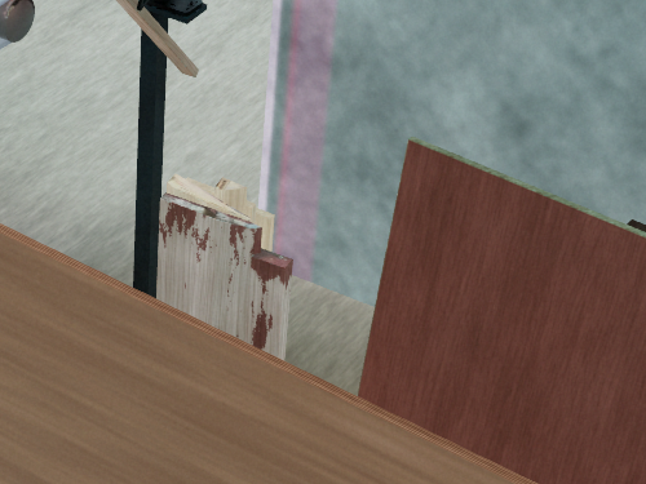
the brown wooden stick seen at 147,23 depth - 13.5 ft
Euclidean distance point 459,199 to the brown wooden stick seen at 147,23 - 2.7 ft
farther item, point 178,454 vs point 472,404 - point 472,404
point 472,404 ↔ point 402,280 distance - 0.9 ft
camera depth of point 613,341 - 11.8 ft
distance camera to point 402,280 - 12.5 ft
